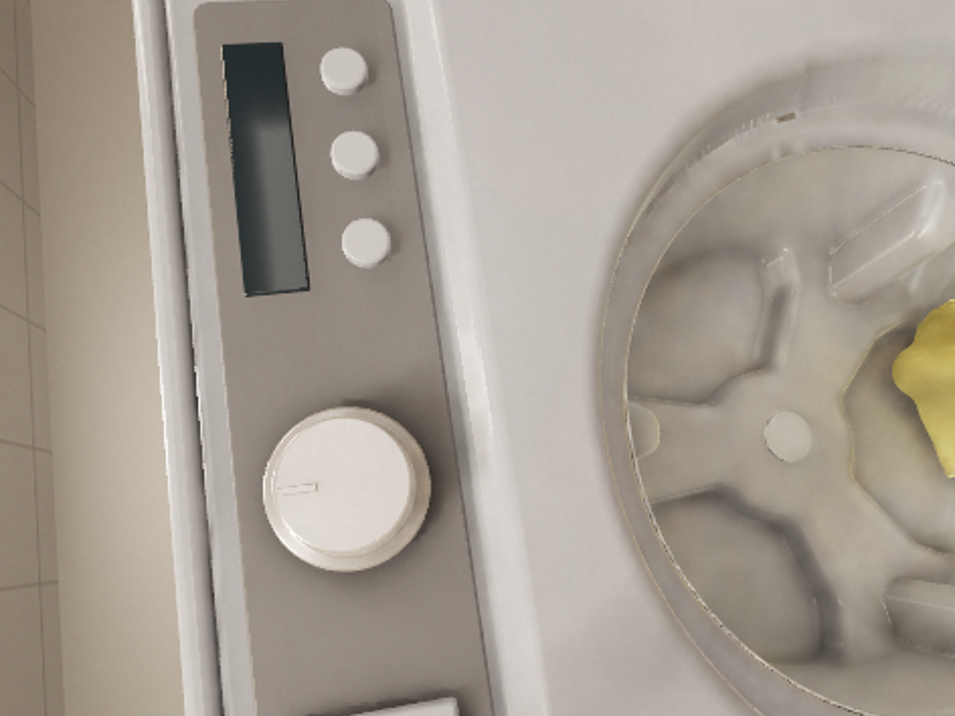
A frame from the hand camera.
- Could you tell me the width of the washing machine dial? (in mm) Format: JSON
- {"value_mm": 50}
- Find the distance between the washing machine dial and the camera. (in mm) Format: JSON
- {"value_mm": 167}
